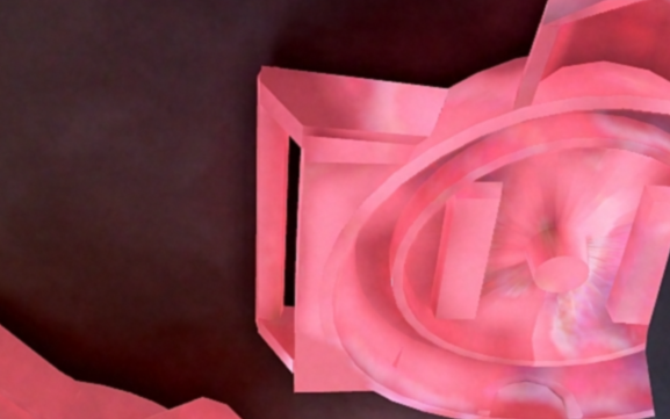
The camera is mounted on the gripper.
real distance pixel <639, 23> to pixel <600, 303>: 1.4 in
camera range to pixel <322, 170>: 3.5 in
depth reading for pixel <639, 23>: 3.4 in
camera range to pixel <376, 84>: 3.7 in
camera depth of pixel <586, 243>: 4.1 in
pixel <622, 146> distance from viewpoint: 3.6 in
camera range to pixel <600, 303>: 4.4 in
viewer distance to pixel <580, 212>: 4.0 in
